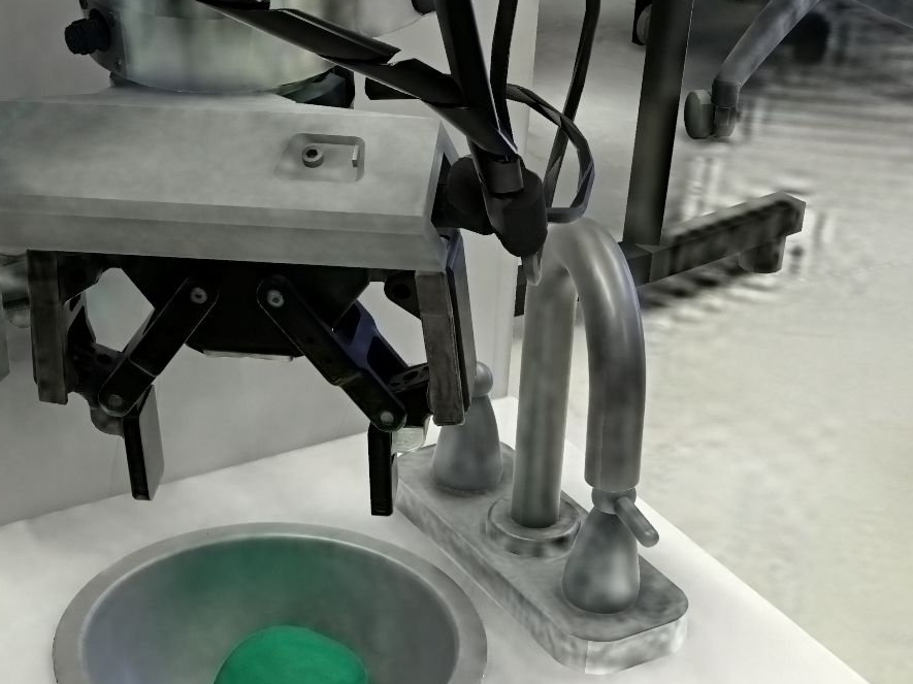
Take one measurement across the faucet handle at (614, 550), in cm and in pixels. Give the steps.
Physical size ≈ 2.6 cm
Opposite edges: (575, 536), (638, 559)
Apparent size = sqrt((638 - 575)^2 + (559 - 536)^2) = 67 px
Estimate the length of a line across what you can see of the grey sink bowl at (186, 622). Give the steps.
Physical size ≈ 16.5 cm
Opposite edges: (52, 653), (487, 653)
Apparent size = 487 - 52 = 435 px
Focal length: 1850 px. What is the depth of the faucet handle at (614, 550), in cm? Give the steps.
Distance = focal length * physical size / apparent size = 1850 * 2.6 / 67 = 71.8 cm
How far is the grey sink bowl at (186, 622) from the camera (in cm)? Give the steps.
Distance = focal length * physical size / apparent size = 1850 * 16.5 / 435 = 70.2 cm
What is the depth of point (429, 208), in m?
0.484
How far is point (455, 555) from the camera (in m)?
0.761
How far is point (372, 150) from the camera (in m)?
0.490
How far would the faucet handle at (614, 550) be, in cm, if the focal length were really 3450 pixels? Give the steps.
Distance = focal length * physical size / apparent size = 3450 * 2.6 / 67 = 133.9 cm
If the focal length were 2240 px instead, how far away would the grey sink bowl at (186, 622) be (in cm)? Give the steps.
Distance = focal length * physical size / apparent size = 2240 * 16.5 / 435 = 85.0 cm
